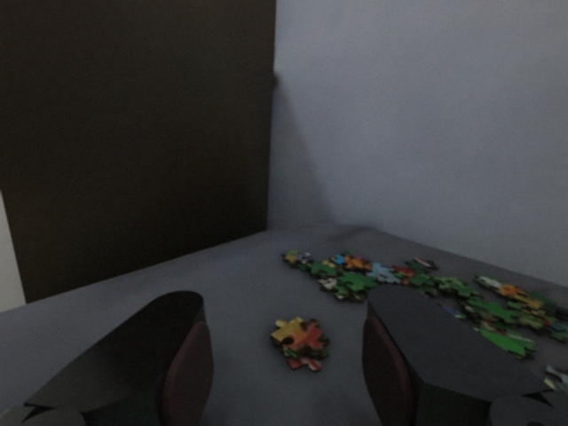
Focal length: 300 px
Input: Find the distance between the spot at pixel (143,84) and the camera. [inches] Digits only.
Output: 14.4
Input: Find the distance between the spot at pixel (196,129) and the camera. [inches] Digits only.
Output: 17.1
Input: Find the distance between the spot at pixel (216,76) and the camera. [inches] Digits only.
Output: 17.2
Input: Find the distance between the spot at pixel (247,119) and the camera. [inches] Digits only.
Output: 19.6
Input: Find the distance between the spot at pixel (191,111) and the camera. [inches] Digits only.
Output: 16.6
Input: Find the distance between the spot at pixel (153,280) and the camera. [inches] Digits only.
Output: 10.3
